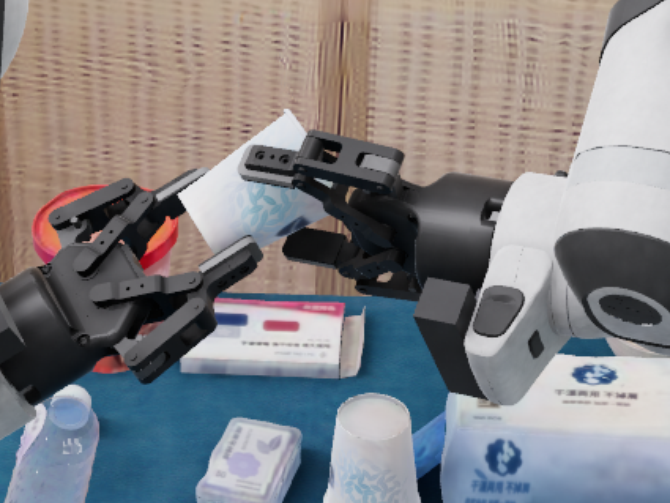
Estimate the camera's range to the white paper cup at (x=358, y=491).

The white paper cup at (x=358, y=491) sits about 1.30 metres away.

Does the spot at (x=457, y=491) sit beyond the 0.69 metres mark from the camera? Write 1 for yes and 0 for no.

1

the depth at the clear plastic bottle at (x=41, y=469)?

That's 1.31 metres.

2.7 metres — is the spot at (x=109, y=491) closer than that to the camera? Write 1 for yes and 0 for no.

1

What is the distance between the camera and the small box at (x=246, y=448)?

Maybe 1.37 metres.

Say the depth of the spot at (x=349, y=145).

Around 1.02 metres.

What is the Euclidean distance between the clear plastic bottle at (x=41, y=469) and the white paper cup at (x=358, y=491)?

Looks like 0.23 metres.

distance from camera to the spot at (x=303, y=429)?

The spot at (x=303, y=429) sits about 1.44 metres away.

